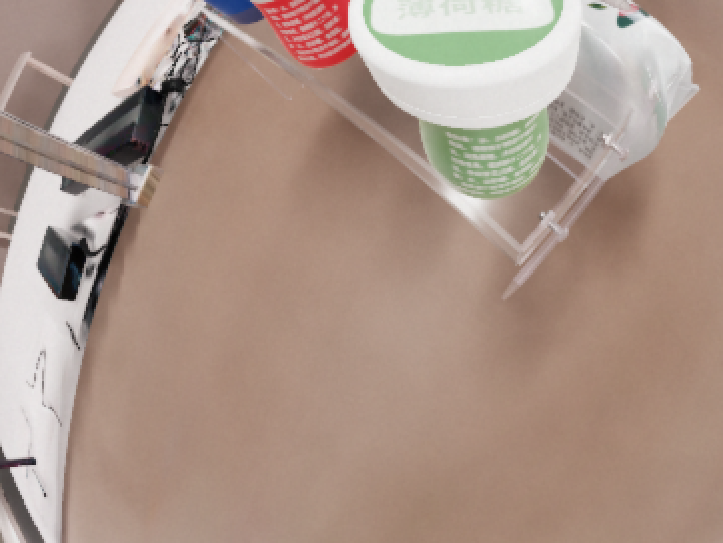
Is the green bottle at (427, 27) further back in the scene than the power supply at (67, 273)?
No
Is the surface at (527, 161) further back in the scene than the surface at (519, 455)?
No
Is the surface at (161, 307) further back in the scene than the surface at (423, 223)?
Yes
